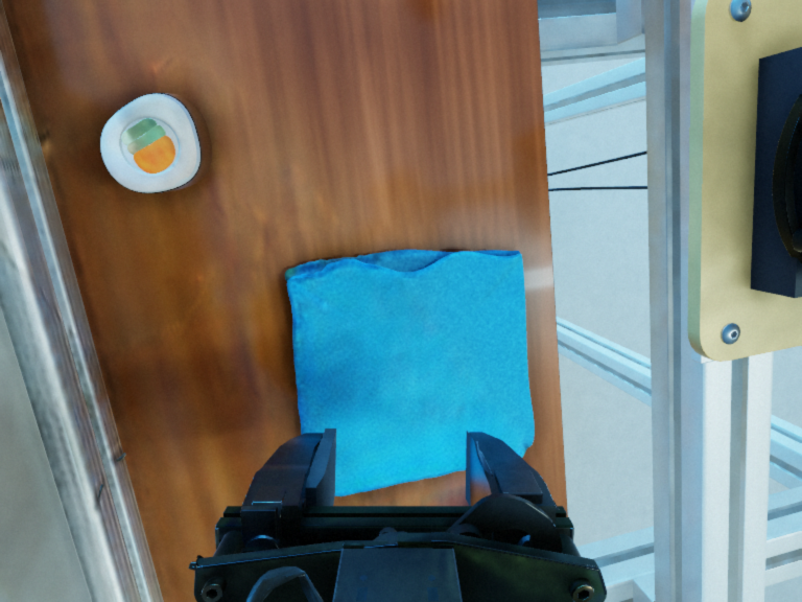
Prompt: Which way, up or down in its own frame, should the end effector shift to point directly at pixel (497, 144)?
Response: Up.

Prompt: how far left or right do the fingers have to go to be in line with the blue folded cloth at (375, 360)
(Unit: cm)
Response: Left: 1.2 cm.

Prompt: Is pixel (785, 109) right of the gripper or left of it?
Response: Right.

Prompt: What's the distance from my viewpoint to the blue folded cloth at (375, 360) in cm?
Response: 23.3 cm.

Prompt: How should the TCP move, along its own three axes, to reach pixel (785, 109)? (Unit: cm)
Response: Right: 13.4 cm, up: 12.6 cm, forward: 1.1 cm.

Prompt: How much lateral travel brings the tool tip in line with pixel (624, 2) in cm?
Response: Right: 10.3 cm.

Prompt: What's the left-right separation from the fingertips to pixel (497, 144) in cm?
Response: Right: 4.2 cm.

